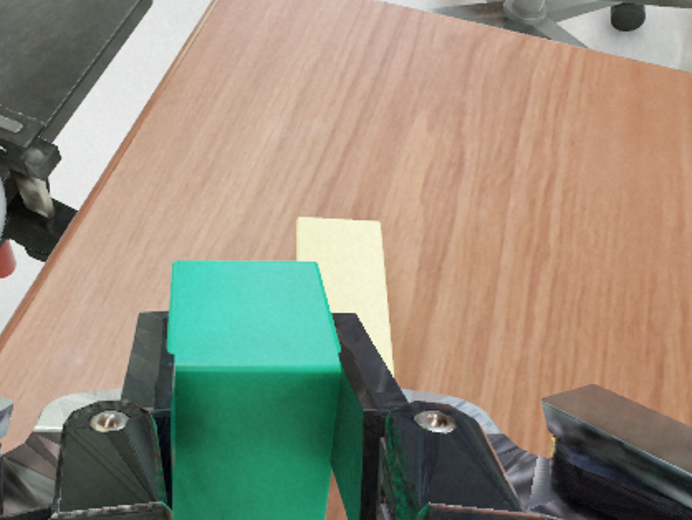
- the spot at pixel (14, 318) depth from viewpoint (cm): 25.3
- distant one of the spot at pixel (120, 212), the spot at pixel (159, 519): spot at pixel (120, 212)
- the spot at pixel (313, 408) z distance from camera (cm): 11.7
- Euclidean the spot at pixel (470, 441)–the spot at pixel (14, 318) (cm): 21.8
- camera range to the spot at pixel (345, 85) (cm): 33.5
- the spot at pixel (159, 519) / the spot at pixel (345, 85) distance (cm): 29.4
